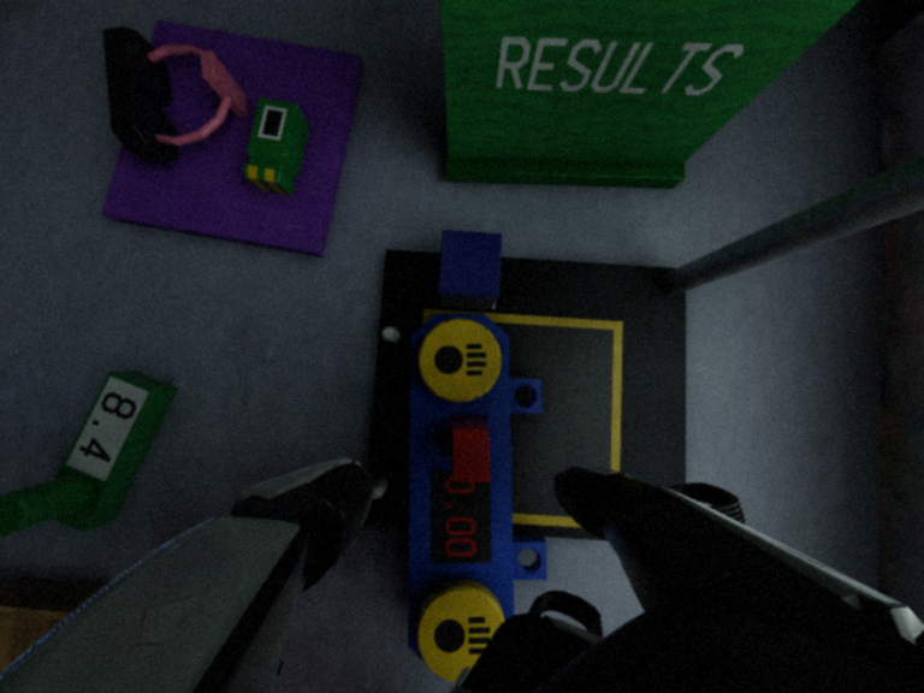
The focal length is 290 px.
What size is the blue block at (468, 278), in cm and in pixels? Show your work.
Actual span ≈ 3.9 cm
Edges: (467, 307), (472, 232)
Span in the image = √((472 − 467)² + (307 − 232)²) = 75 px
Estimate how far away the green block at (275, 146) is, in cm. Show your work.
Actual span ≈ 4.7 cm
Edges: (265, 191), (286, 102)
Span in the image = √((286 − 265)² + (191 − 102)²) = 91 px
Distance = focal length × actual span ÷ span in the image = 290 × 4.7 ÷ 91 = 15.0 cm
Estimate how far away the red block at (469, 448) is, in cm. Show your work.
Actual span ≈ 1.4 cm
Edges: (452, 448), (489, 448)
Span in the image = 489 − 452 = 37 px
Distance = focal length × actual span ÷ span in the image = 290 × 1.4 ÷ 37 = 11.0 cm
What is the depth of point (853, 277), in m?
0.170
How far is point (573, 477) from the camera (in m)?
0.104
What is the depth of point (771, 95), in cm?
17.9
